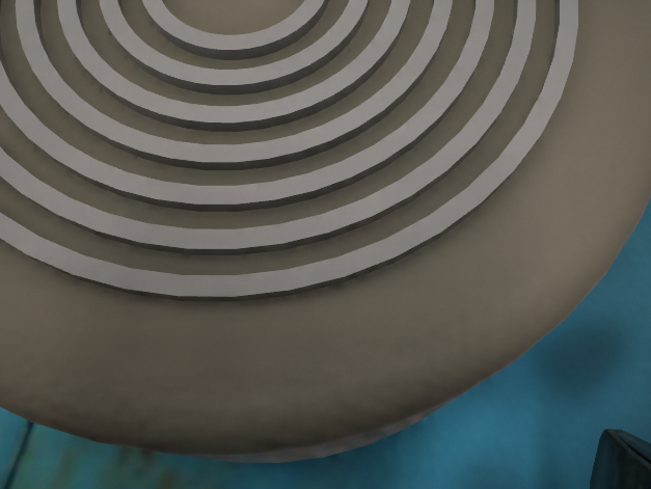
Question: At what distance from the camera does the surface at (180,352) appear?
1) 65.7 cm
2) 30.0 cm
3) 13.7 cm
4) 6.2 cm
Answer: 4) 6.2 cm

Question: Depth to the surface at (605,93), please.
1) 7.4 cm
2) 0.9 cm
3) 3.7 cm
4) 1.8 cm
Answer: 1) 7.4 cm

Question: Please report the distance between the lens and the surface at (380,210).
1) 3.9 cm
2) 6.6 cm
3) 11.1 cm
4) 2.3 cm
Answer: 2) 6.6 cm

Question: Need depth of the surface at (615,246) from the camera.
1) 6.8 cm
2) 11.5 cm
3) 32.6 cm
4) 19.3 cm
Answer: 1) 6.8 cm

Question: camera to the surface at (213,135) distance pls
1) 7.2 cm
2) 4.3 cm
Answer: 1) 7.2 cm

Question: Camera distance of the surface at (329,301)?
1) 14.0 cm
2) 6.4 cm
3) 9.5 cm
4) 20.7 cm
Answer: 2) 6.4 cm

